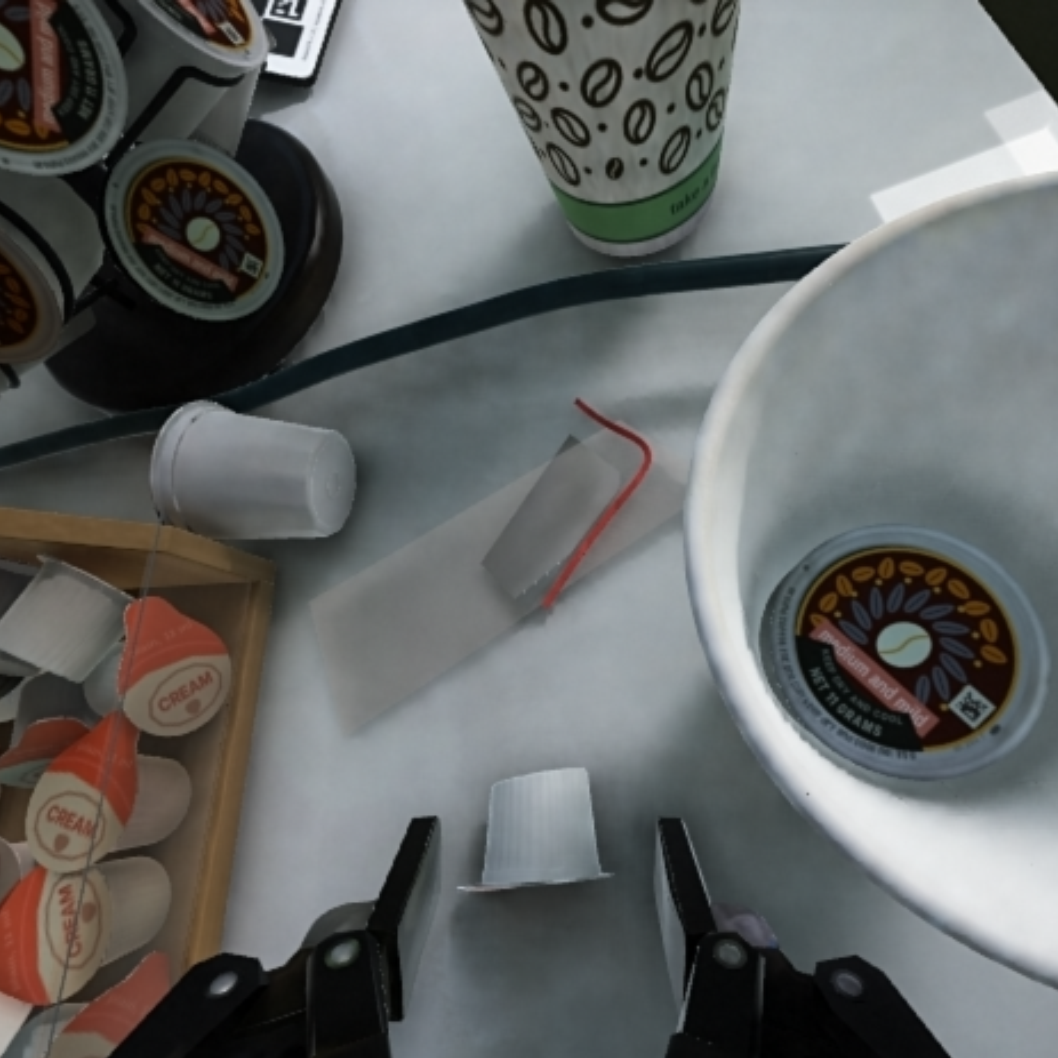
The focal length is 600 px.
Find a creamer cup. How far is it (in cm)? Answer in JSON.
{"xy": [554, 803], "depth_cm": 15.1}
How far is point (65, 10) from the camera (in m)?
0.143
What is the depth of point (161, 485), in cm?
18.2
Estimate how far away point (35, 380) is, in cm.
27.9
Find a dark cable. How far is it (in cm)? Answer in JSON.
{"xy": [451, 321], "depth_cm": 18.9}
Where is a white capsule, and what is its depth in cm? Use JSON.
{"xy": [238, 487], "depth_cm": 18.4}
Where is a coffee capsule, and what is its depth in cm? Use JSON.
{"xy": [931, 670], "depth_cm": 11.6}
